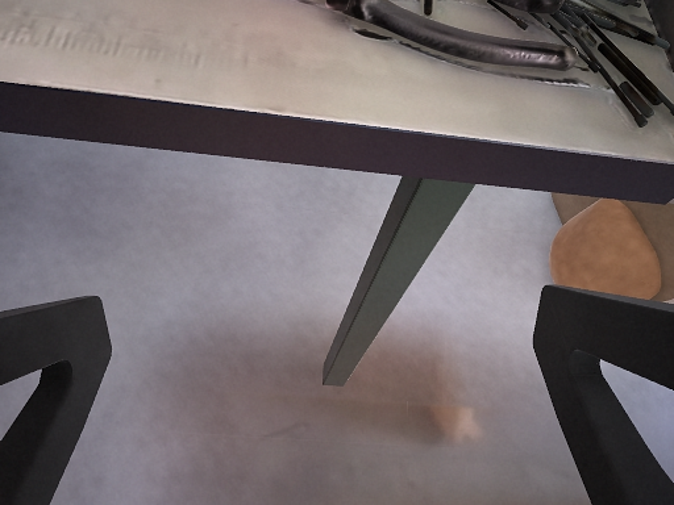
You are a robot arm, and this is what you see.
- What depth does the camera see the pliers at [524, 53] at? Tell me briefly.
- Along the camera's viewing axis, the pliers at [524, 53] is 212 millimetres out.
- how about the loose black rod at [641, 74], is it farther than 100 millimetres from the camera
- Yes.
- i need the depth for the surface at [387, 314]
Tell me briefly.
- The depth of the surface at [387, 314] is 559 millimetres.
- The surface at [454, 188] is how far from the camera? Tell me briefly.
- In this image, the depth of the surface at [454, 188] is roughly 340 millimetres.
